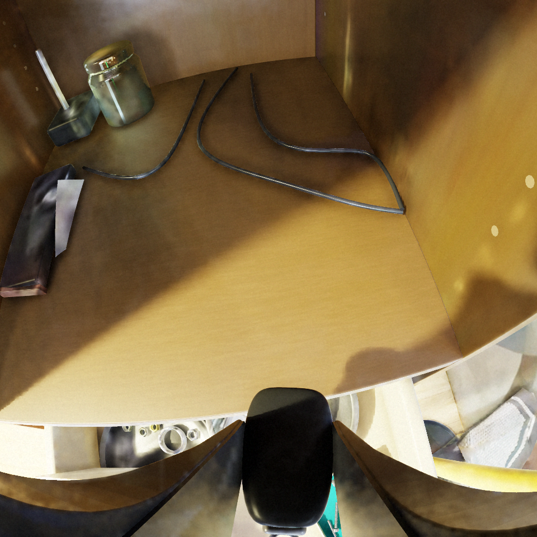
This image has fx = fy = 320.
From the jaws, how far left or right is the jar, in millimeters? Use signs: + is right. -168
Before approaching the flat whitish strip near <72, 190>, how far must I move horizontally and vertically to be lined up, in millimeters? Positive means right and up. [-198, 57]
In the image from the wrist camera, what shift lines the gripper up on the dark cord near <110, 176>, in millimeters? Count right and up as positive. [-161, 63]
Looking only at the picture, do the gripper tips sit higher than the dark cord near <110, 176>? no
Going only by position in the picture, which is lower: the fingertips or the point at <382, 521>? the point at <382, 521>
